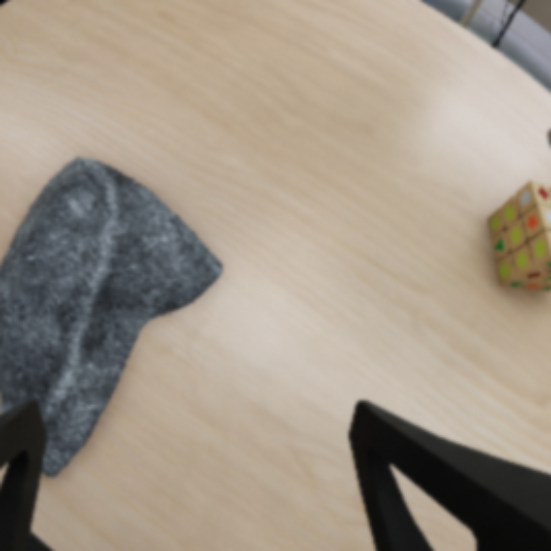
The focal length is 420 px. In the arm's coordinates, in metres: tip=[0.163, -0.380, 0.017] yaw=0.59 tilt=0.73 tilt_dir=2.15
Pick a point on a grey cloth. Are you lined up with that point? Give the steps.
Grey cloth: pixel (98, 228)
Going straight down, the gripper lands at: (196, 424)
Offset right in the image ~ -0.056 m
Offset up in the image ~ 0.102 m
Image right, in the arm's axes = (cos(yaw), sin(yaw)) = (cos(0.59), sin(0.59)) = (0.831, 0.556)
Image up, in the arm's axes = (-sin(yaw), cos(yaw)) = (-0.556, 0.831)
Move = offset right * image right + offset up * image up = -0.056 * (0.831, 0.556) + 0.102 * (-0.556, 0.831) = (-0.103, 0.054) m
New position = tip + move = (0.163, -0.380) + (-0.103, 0.054) = (0.060, -0.326) m
Distance to move = sqrt((-0.103)**2 + 0.054**2) = 0.116 m
Lined up (within 0.02 m)? 0.116 >= 0.02, so no
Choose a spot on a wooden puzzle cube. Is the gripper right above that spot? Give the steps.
Wooden puzzle cube: pixel (547, 228)
Going straight down, the gripper lands at: (196, 424)
Offset right in the image ~ 0.215 m
Offset up in the image ~ 0.099 m
Image right, in the arm's axes = (cos(yaw), sin(yaw)) = (cos(0.59), sin(0.59)) = (0.831, 0.556)
Image up, in the arm's axes = (-sin(yaw), cos(yaw)) = (-0.556, 0.831)
Move = offset right * image right + offset up * image up = 0.215 * (0.831, 0.556) + 0.099 * (-0.556, 0.831) = (0.124, 0.202) m
New position = tip + move = (0.163, -0.380) + (0.124, 0.202) = (0.287, -0.178) m
Distance to move = sqrt(0.124**2 + 0.202**2) = 0.237 m
Lined up (within 0.02 m)? 0.237 >= 0.02, so no
